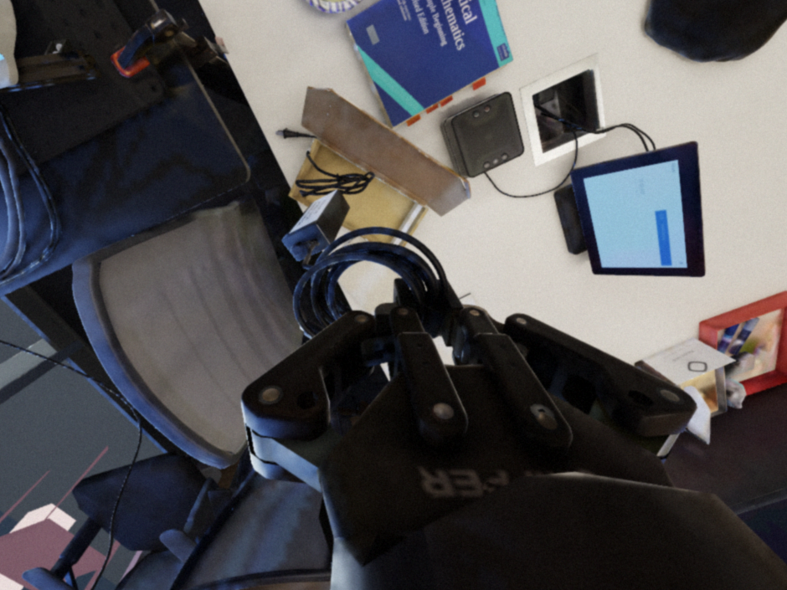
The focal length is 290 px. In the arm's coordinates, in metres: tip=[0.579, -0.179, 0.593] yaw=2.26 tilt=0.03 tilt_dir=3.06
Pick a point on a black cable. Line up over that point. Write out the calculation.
Black cable: at (367, 180)
Where the gripper would land: (376, 193)
Offset right in the picture ~ -0.023 m
Offset up in the picture ~ 0.038 m
Picture right, in the arm's axes = (cos(yaw), sin(yaw)) = (cos(2.26), sin(2.26)) = (-0.636, 0.772)
Picture up, in the arm's axes = (-sin(yaw), cos(yaw)) = (-0.772, -0.636)
Move = offset right * picture right + offset up * picture up = -0.023 * (-0.636, 0.772) + 0.038 * (-0.772, -0.636) = (-0.015, -0.042) m
New position = tip + move = (0.579, -0.179) + (-0.015, -0.042) = (0.564, -0.221) m
Length of the move = sqrt((-0.015)**2 + (-0.042)**2) = 0.045 m
Lined up before moving (within 0.02 m)? 0.045 >= 0.02, so no
